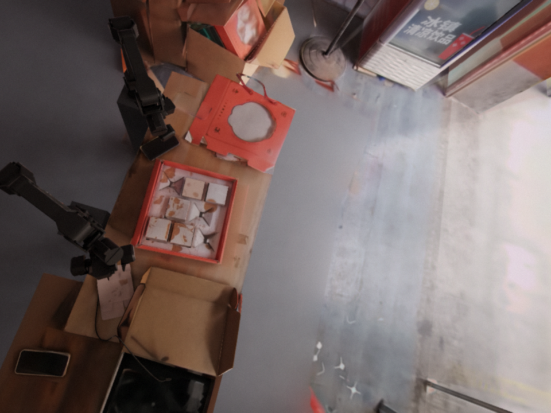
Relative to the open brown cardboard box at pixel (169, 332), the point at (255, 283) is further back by 92 cm.
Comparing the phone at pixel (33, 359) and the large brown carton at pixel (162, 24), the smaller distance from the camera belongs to the phone.
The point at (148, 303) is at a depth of 109 cm.
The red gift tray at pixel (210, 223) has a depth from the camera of 122 cm.
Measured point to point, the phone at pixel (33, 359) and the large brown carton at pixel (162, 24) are 184 cm apart.
